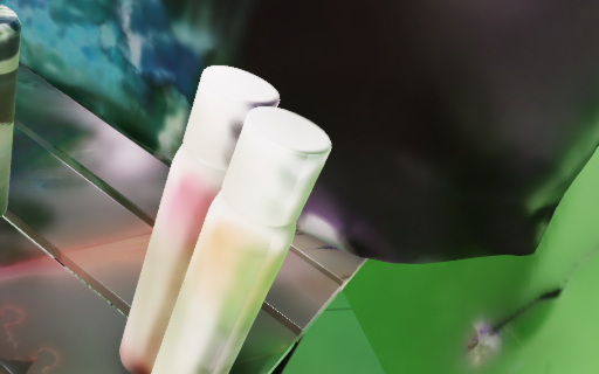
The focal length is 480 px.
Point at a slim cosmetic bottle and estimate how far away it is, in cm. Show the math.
Location: (222, 306)
Edges: (183, 280), (258, 312)
Apparent size = √((258 − 183)² + (312 − 280)²) = 82 px
Physical size ≈ 3.0 cm
Distance = focal length × physical size ÷ apparent size = 480 × 3.0 ÷ 82 = 17.6 cm
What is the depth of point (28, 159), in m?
0.328
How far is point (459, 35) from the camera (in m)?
0.316
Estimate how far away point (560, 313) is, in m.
0.678
